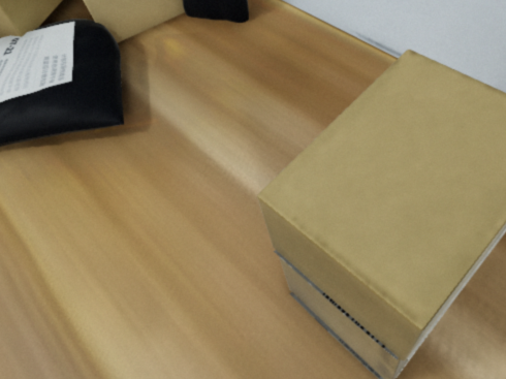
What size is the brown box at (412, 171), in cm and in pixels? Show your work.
Real span ≈ 13.9 cm
Endpoints: (320, 294), (481, 81)
Span in pixels = √((481 - 320)² + (294 - 81)²) = 267 px
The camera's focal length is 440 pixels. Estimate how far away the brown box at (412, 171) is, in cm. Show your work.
Distance = focal length × real span / span in pixels = 440 × 13.9 / 267 = 22.9 cm
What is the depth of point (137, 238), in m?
0.377
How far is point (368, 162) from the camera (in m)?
0.216
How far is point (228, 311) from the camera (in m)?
0.327
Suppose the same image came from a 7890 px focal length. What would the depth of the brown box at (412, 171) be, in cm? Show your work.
Distance = focal length × real span / span in pixels = 7890 × 13.9 / 267 = 410.8 cm
